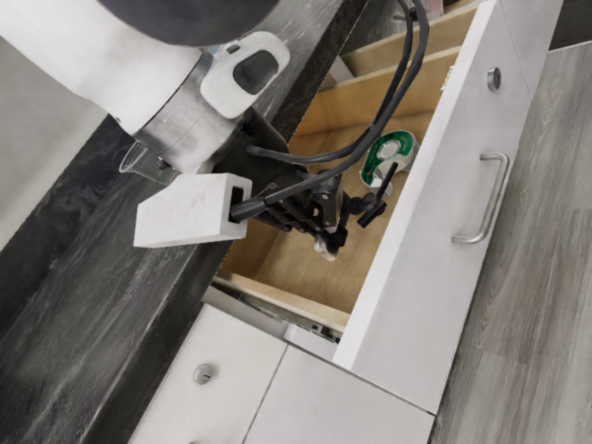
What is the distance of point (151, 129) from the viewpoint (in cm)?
24.0

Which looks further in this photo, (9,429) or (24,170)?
(24,170)

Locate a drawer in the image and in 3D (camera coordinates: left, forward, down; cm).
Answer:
[526, 16], at (-28.2, 42.6, -25.1)

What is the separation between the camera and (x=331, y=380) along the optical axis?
1.897 ft

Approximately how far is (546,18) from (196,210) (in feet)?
1.81

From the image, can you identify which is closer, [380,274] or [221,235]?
[221,235]

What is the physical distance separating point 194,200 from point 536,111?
1.40 metres

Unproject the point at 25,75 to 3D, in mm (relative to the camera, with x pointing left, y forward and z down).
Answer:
(596, 766, -323)

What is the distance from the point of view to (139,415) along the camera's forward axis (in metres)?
0.38

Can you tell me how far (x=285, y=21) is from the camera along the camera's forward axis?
0.66m

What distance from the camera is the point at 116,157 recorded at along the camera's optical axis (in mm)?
881

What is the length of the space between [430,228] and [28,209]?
0.87 metres

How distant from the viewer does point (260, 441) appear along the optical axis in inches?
19.22

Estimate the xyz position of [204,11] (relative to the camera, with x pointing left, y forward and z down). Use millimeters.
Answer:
(37, 141, -85)

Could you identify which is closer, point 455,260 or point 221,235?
point 221,235

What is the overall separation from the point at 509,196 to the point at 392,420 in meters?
0.80

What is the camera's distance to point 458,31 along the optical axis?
1.506 feet

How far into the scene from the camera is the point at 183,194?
0.789 ft
